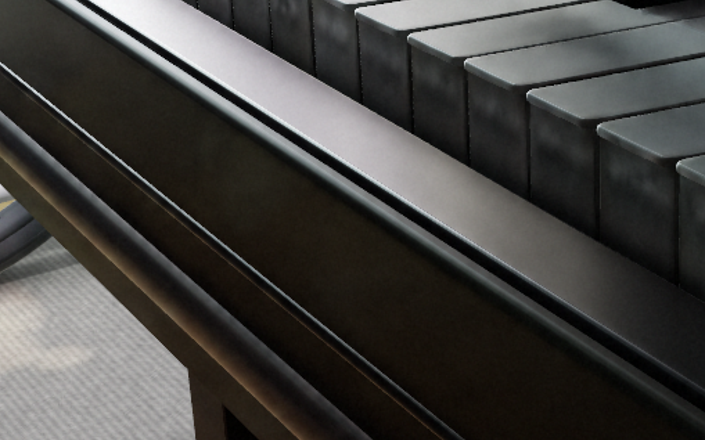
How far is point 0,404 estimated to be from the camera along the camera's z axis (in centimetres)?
199.0

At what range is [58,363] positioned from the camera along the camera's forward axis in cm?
206.6

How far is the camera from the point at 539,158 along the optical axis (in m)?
0.392

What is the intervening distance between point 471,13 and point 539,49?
3.2cm

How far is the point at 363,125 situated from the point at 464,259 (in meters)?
0.072

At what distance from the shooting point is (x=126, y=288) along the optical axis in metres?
0.558

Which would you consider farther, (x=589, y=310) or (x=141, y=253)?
(x=141, y=253)

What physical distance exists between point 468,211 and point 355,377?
5.2cm

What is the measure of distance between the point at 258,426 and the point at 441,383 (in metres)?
0.105

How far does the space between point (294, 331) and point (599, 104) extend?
0.332ft

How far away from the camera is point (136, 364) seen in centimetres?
205.0

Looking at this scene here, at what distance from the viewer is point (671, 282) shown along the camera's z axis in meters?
0.360

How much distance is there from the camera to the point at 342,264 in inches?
16.52

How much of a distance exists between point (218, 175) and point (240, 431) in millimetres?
489

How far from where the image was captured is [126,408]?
1.962m

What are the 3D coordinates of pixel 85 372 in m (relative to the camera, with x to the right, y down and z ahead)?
(-0.257, 0.147, 2.041)

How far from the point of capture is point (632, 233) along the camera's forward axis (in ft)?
1.206

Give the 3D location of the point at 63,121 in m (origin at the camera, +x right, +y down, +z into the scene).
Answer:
(-0.079, -0.027, 0.575)

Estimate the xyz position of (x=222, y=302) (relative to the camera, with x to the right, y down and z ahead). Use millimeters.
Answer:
(-30, 19, 490)
